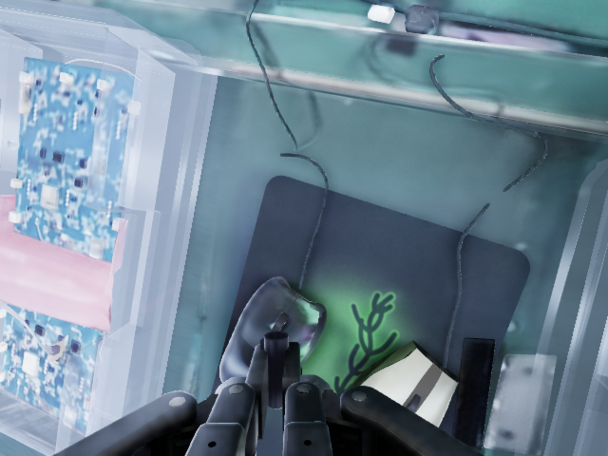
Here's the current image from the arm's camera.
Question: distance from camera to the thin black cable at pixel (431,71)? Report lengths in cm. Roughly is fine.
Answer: 21 centimeters

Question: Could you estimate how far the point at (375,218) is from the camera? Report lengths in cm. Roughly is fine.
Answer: 25 centimeters

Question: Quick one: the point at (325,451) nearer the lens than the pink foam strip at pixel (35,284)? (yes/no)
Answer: yes

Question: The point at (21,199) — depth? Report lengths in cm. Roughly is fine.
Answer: 28 centimeters

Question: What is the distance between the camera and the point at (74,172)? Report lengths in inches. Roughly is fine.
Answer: 10 inches

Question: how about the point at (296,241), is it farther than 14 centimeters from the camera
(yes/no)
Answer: yes

